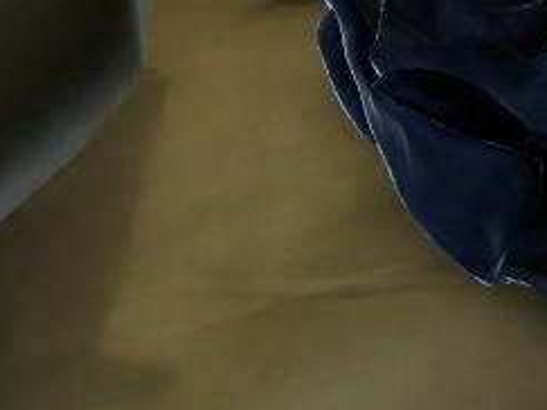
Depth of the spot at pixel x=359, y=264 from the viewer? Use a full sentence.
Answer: The estimated depth of the spot at pixel x=359, y=264 from the camera is 857 millimeters.
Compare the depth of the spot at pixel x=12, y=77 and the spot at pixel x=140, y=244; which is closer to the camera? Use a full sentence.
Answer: Between the spot at pixel x=12, y=77 and the spot at pixel x=140, y=244, the one that comes first in depth is the spot at pixel x=12, y=77.
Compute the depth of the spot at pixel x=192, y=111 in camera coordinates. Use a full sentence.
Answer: Relative to the camera, the spot at pixel x=192, y=111 sits at a depth of 984 millimeters.
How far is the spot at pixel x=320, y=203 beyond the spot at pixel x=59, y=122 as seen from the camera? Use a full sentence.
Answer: With the spot at pixel x=59, y=122 set to zero depth, the spot at pixel x=320, y=203 sits at 551 millimeters.
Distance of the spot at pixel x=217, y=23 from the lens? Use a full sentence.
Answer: The range from the camera to the spot at pixel x=217, y=23 is 1025 millimeters.
